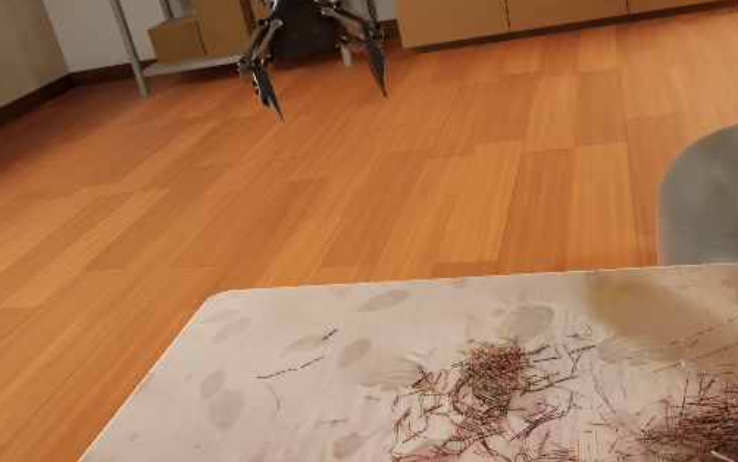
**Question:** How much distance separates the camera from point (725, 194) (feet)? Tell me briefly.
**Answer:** The range from the camera to point (725, 194) is 3 feet.

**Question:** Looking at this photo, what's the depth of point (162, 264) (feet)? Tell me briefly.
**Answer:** The depth of point (162, 264) is 6 feet.

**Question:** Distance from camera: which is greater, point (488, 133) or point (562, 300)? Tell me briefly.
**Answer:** Of point (488, 133) and point (562, 300), the more distant from the viewpoint is point (488, 133).

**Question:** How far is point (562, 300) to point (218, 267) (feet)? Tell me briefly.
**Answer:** Straight-line distance, point (562, 300) to point (218, 267): 4 feet.

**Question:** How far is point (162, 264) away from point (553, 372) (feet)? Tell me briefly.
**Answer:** Measured in 3D, the distance from point (162, 264) to point (553, 372) is 4 feet.

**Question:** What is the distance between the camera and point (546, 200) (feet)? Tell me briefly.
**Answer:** The distance between the lens and point (546, 200) is 5 feet.

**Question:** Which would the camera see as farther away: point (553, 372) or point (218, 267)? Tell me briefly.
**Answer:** For point (553, 372) versus point (218, 267), the deeper object is point (218, 267).

